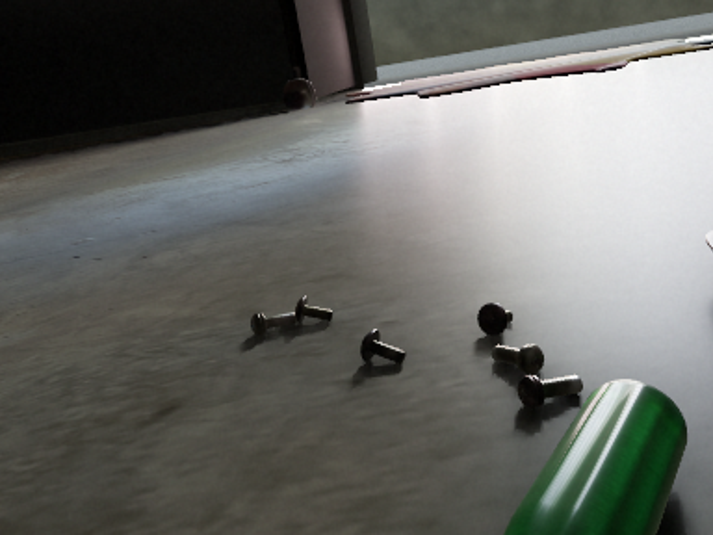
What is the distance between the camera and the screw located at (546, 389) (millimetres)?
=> Around 162 mm
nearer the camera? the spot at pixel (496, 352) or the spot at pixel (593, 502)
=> The spot at pixel (593, 502)
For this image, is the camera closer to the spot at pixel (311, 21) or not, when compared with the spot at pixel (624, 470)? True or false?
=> False
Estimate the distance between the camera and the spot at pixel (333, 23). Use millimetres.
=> Around 1937 mm
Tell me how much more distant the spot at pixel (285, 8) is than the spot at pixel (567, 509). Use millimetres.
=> Around 1489 mm
